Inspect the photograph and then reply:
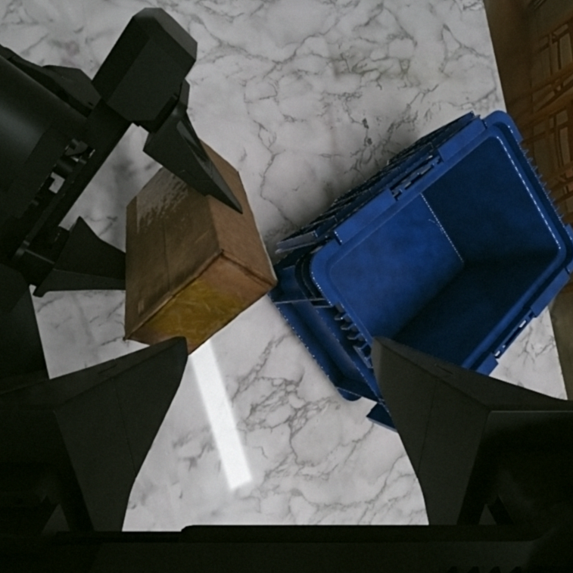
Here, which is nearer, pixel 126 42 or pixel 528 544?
pixel 528 544

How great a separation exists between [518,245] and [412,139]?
20.6cm

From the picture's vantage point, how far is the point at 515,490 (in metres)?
0.074

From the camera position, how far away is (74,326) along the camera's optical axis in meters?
0.369

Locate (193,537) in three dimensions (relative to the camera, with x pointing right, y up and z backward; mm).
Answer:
(-17, -45, -66)

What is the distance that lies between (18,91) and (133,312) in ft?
0.383

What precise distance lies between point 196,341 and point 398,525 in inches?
6.99

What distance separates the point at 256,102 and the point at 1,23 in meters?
0.260

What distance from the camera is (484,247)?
1.657 feet

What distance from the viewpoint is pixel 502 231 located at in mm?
469

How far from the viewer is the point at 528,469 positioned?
2.95 inches

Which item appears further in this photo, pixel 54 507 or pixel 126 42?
pixel 126 42

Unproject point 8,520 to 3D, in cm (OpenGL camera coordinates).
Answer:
(-5.7, -4.8, -7.7)

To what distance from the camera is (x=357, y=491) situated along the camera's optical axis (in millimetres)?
466

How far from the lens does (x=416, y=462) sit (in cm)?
11.2

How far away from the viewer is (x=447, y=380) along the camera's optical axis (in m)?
0.095
